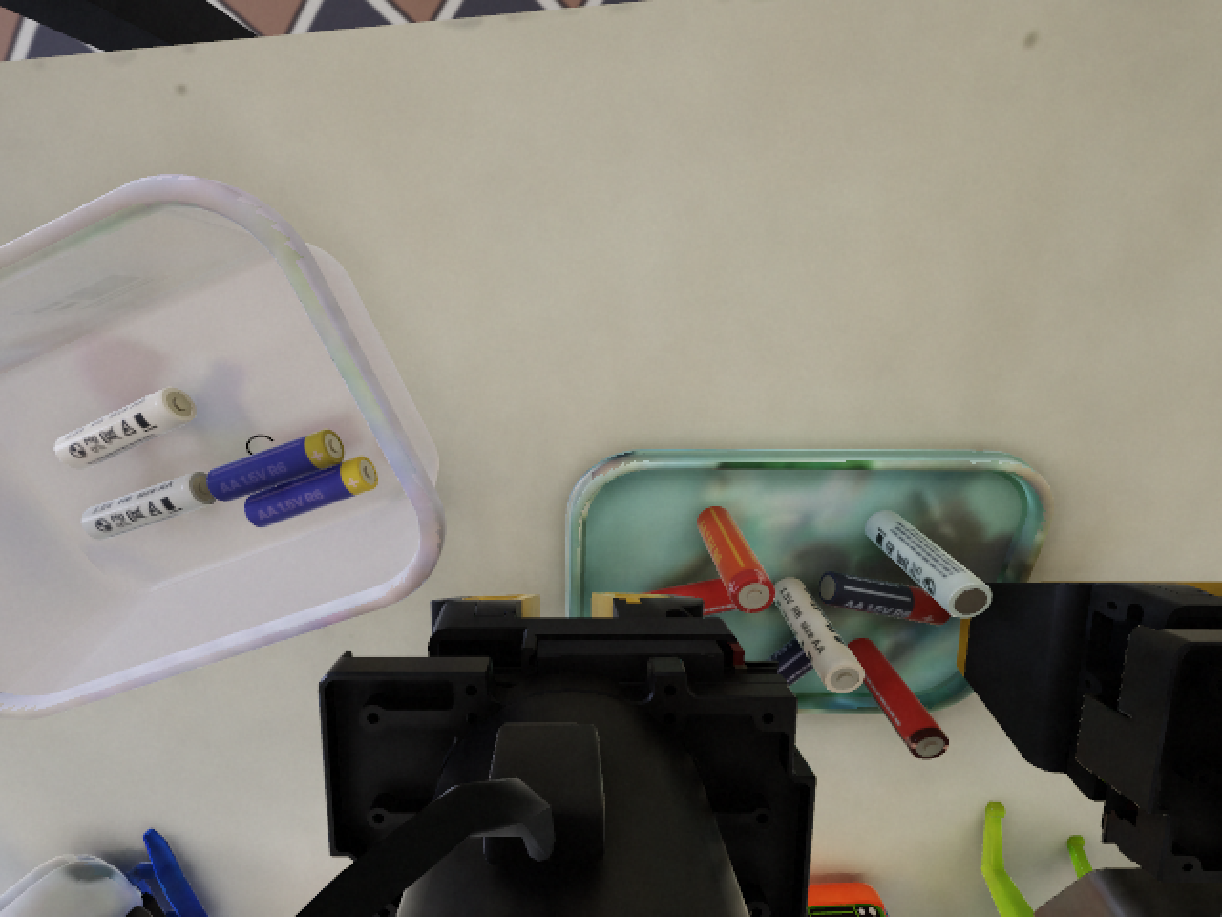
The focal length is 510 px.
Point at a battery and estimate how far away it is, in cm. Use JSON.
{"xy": [228, 482], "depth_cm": 18.3}
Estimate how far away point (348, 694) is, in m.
0.11
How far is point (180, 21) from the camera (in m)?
0.33
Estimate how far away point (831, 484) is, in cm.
19.5
